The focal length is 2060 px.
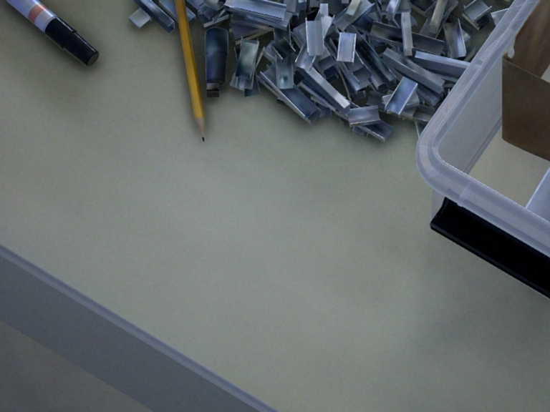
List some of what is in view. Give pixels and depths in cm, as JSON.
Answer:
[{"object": "metal strip", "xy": [456, 68], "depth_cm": 156.0}]

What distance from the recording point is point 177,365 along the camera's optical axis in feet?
5.70

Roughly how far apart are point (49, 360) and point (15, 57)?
0.75 m

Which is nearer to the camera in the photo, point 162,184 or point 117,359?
point 162,184

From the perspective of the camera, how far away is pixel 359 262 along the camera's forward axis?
1.53m

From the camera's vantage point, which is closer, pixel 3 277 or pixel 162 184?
pixel 162 184

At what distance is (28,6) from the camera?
62.92 inches

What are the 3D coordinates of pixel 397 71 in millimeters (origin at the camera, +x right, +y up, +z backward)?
(94, 103, -1571)

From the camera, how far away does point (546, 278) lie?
1426mm

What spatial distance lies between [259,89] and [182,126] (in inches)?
2.60

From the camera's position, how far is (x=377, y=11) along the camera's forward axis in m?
1.60

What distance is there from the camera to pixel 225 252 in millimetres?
1535

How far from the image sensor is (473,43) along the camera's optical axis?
160.1cm

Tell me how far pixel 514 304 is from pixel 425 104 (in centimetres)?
17.5

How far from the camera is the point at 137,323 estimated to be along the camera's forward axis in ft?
4.97

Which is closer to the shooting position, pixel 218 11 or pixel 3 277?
pixel 218 11

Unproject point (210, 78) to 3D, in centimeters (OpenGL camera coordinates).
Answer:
(-5.0, 9.8, -157.5)

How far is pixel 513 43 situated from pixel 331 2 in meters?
0.19
